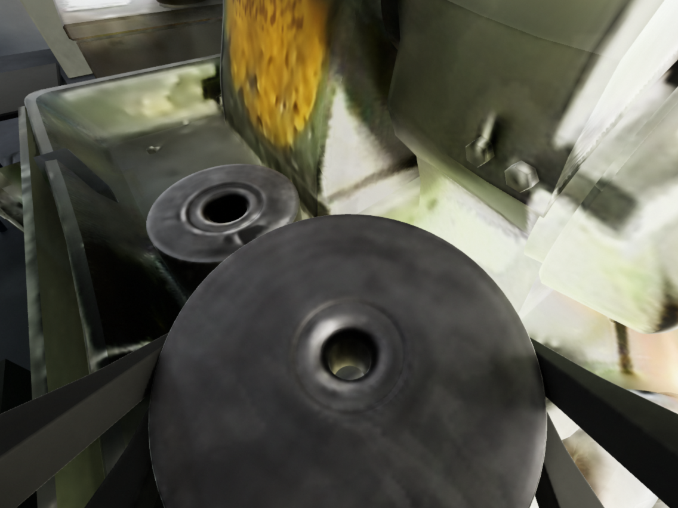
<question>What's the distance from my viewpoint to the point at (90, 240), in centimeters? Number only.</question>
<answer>20.6</answer>
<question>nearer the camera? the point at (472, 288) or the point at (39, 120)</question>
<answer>point at (472, 288)</answer>
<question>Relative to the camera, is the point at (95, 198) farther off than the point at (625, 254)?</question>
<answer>Yes</answer>
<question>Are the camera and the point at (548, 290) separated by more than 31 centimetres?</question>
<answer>No</answer>
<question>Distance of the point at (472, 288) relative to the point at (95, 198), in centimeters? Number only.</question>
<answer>27.2</answer>
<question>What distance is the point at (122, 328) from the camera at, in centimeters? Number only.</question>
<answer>17.2</answer>
